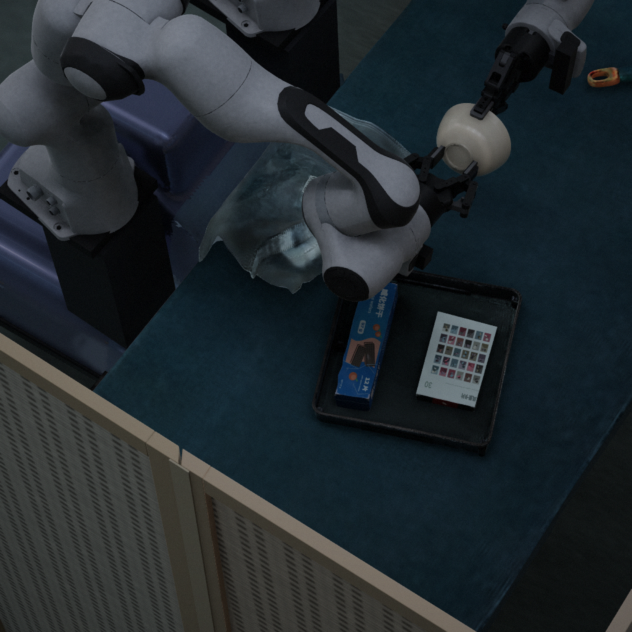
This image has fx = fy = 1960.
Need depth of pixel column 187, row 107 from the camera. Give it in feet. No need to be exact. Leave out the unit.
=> 9
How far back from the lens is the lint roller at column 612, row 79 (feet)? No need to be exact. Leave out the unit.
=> 11
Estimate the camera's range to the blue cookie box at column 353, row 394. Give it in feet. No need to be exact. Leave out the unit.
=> 10
